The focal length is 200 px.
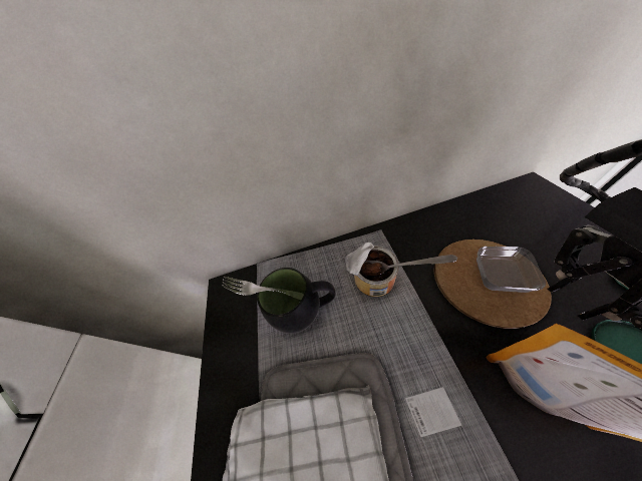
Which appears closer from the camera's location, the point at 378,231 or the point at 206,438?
the point at 206,438

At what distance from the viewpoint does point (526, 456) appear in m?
0.261

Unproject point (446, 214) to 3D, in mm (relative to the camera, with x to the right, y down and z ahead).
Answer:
(314, -64, 508)

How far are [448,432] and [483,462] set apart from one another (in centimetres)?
4.2

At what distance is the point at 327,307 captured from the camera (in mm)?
421

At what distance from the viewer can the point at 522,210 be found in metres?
0.477

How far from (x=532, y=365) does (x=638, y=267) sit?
0.165 metres

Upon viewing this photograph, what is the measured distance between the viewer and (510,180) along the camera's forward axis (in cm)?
53.7

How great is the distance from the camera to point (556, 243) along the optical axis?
0.418 metres

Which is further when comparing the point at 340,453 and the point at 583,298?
the point at 583,298

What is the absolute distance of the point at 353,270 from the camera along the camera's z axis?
1.261 ft

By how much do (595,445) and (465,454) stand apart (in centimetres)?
15.7

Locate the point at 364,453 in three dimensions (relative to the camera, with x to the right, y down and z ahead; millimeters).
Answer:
(56, 275, 262)

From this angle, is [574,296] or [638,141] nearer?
[638,141]

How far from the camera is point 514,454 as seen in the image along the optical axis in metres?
0.264

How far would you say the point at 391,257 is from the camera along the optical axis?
39.6cm

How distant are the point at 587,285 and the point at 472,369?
269 mm
